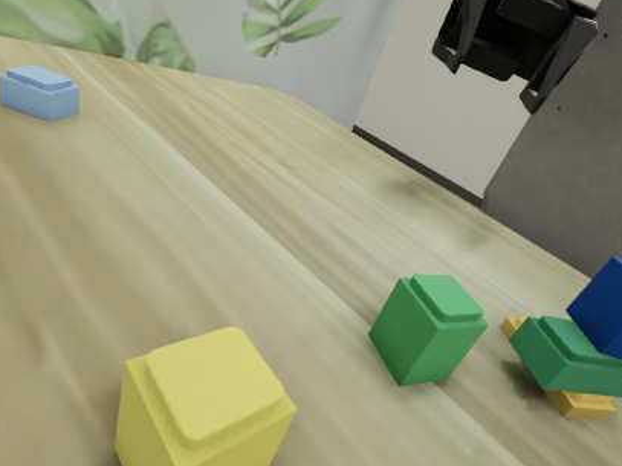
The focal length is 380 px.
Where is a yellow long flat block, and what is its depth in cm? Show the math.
Location: (590, 404)
Edge pixels: (551, 403), (615, 409)
Span in pixels = √((615 − 551)² + (409 − 403)²) = 64 px
Real span ≈ 3.5 cm
Distance = focal length × real span ÷ span in pixels = 380 × 3.5 ÷ 64 = 20.8 cm
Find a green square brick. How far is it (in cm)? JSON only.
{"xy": [445, 329], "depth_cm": 15.7}
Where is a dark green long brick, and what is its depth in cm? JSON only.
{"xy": [544, 339], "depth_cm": 19.1}
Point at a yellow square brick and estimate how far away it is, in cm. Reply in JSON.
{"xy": [230, 402], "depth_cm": 9.0}
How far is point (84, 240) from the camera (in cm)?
17.8
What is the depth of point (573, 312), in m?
0.207
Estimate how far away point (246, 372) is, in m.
0.099
